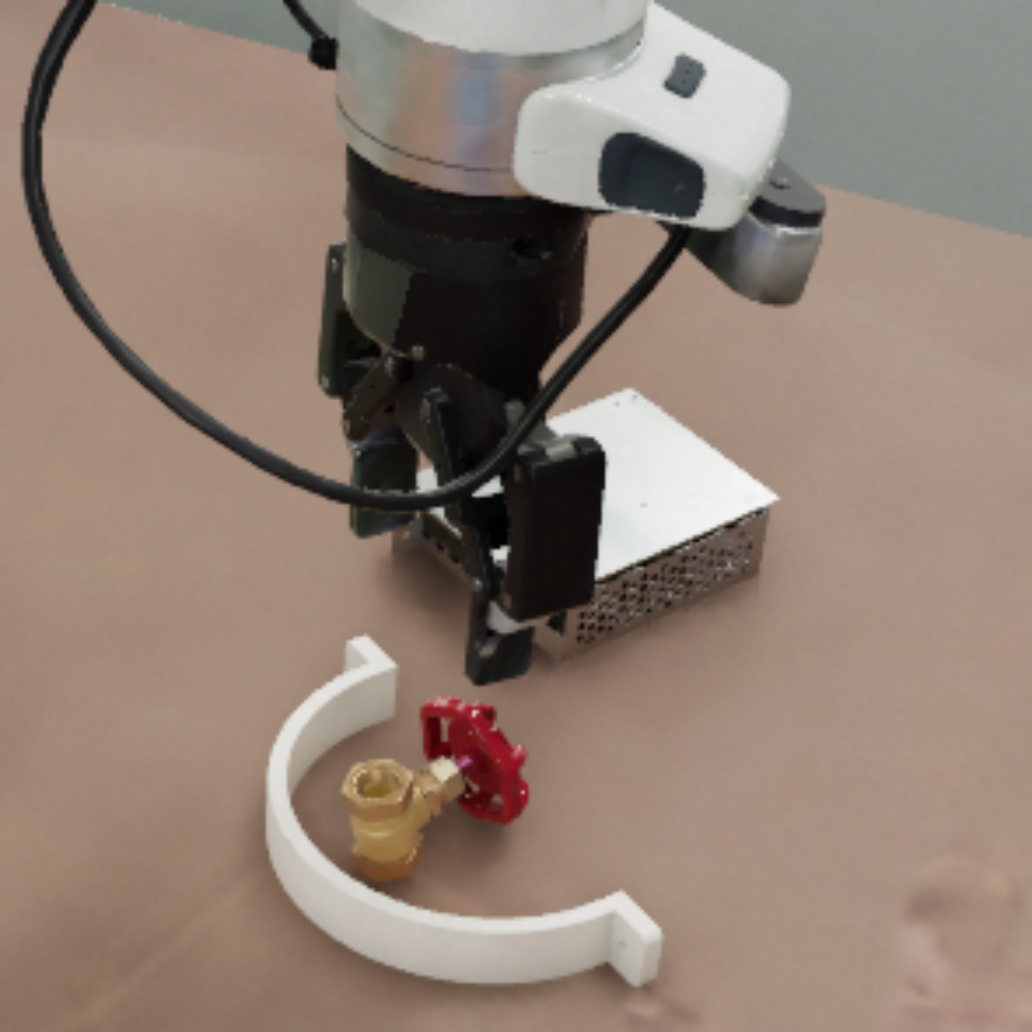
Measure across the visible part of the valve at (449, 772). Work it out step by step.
Real size: about 6.6 cm
Edges: (350, 822), (510, 742)
Apparent size = sqrt((510 - 350)^2 + (822 - 742)^2) = 179 px
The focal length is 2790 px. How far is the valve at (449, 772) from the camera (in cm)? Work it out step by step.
Distance = focal length * real size / apparent size = 2790 * 6.6 / 179 = 102.9 cm
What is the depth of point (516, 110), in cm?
77.8
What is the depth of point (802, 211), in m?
0.827
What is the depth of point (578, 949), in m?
1.005
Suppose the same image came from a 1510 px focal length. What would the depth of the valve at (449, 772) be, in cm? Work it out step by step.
Distance = focal length * real size / apparent size = 1510 * 6.6 / 179 = 55.7 cm
